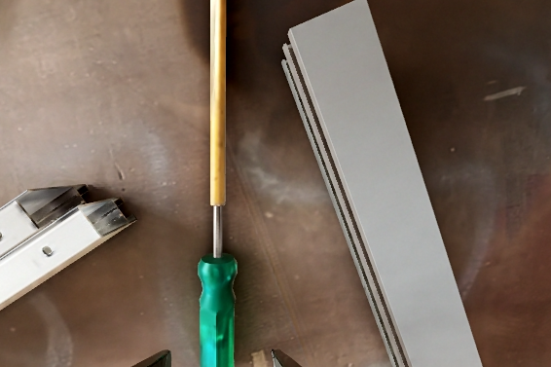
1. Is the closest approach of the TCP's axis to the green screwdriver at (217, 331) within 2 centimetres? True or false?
True
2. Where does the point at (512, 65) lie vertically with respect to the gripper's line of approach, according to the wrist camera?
18.4 centimetres up
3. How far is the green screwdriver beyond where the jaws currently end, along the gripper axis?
Approx. 1.6 centimetres
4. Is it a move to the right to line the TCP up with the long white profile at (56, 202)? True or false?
False
